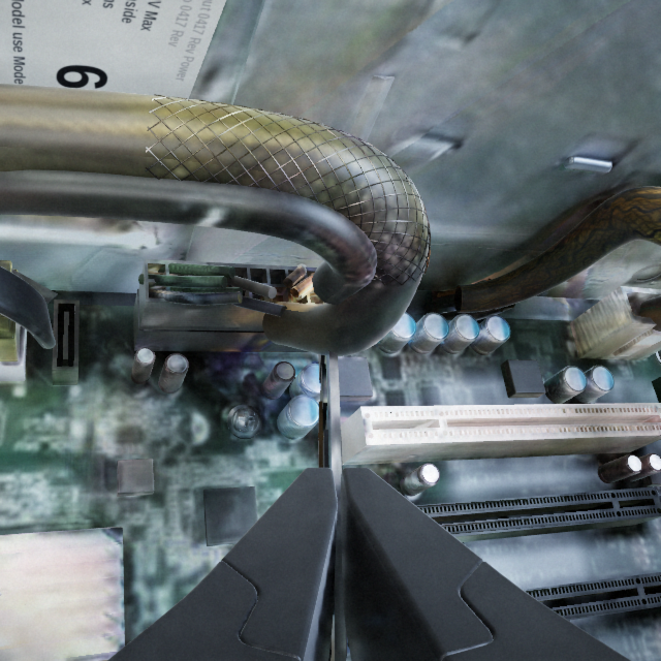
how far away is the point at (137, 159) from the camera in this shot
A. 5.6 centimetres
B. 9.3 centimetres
B
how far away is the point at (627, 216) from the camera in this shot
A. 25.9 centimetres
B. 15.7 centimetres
B
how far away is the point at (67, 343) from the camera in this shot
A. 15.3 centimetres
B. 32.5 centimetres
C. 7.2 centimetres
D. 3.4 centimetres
A
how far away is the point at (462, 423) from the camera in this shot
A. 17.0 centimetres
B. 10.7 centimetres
A
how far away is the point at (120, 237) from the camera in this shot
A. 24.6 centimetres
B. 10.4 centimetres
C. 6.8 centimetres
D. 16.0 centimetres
D
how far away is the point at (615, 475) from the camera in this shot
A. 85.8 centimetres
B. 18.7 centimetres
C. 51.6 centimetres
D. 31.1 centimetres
B
